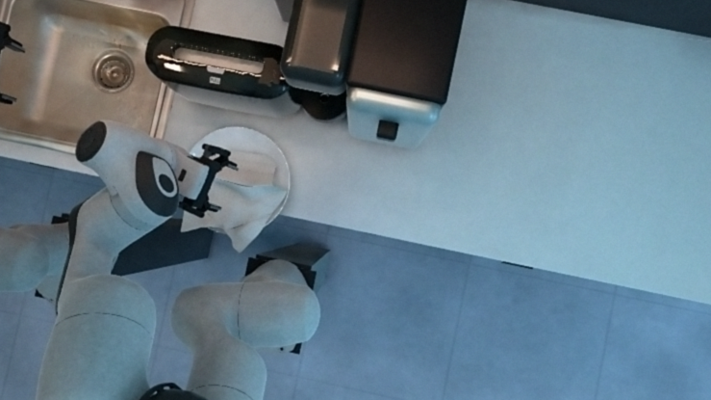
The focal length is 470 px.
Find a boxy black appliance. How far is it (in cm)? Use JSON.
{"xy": [391, 27], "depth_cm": 83.8}
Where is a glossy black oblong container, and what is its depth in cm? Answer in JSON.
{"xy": [204, 80], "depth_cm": 97.3}
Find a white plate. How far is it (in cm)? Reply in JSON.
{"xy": [257, 146], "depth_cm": 113.6}
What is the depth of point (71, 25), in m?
1.301
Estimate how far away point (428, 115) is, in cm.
83.5
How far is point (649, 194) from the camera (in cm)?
112.0
